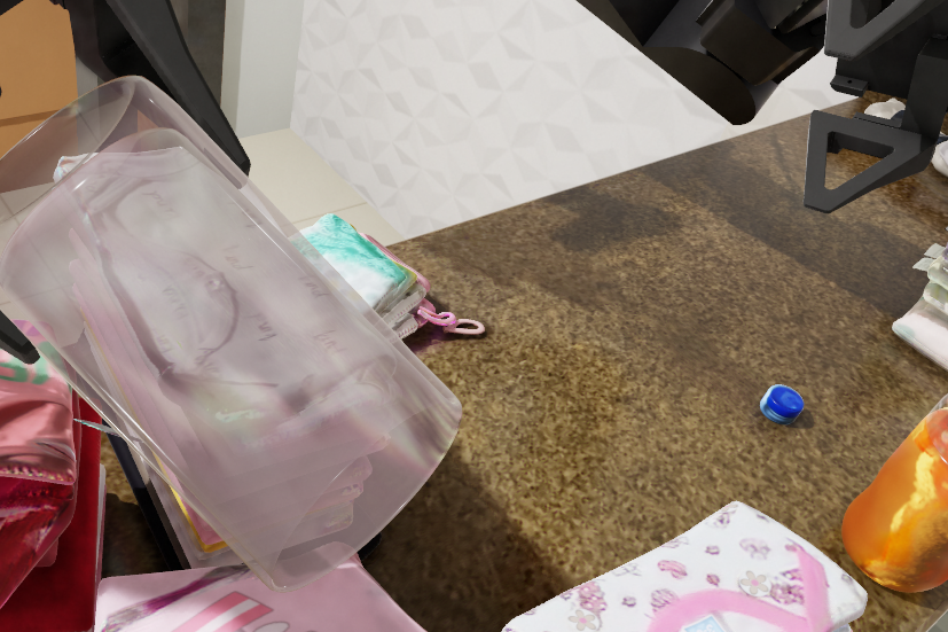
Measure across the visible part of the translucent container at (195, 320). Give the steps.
Real span ≈ 12.2 cm
Edge pixels: (23, 138), (388, 523)
Apparent span = sqrt((388 - 23)^2 + (523 - 138)^2) = 531 px
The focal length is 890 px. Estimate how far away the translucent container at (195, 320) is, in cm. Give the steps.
Distance = focal length * real span / apparent span = 890 * 12.2 / 531 = 20.4 cm
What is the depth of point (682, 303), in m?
0.882
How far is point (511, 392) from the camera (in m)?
0.746
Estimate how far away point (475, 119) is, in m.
2.065
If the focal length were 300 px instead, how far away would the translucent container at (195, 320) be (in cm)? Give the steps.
Distance = focal length * real span / apparent span = 300 * 12.2 / 531 = 6.9 cm
